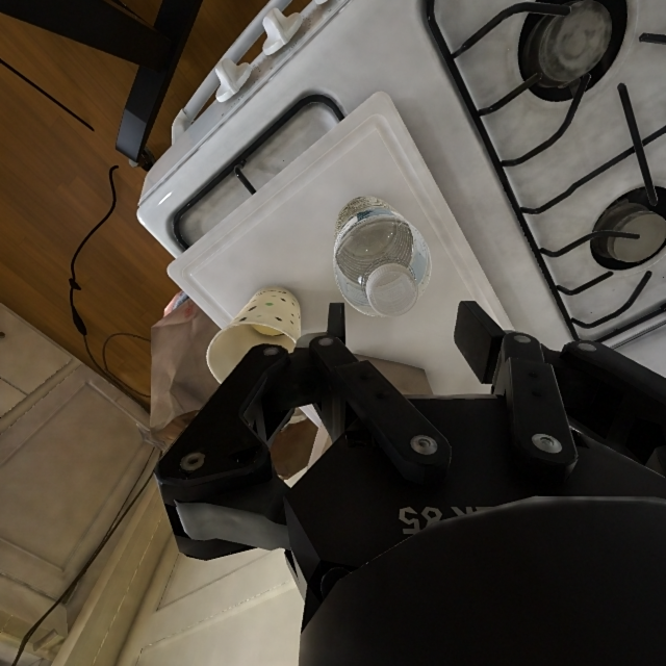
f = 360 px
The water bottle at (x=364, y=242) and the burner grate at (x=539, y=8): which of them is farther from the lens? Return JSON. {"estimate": "burner grate"}
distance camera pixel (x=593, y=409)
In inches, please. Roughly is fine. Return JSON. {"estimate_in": 5}
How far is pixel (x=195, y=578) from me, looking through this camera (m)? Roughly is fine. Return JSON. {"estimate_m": 1.07}
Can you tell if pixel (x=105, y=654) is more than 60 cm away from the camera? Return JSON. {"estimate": true}
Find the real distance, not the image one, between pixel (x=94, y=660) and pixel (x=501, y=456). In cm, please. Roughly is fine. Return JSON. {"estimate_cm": 143}
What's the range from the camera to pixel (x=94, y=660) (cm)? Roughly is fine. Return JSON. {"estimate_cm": 98}
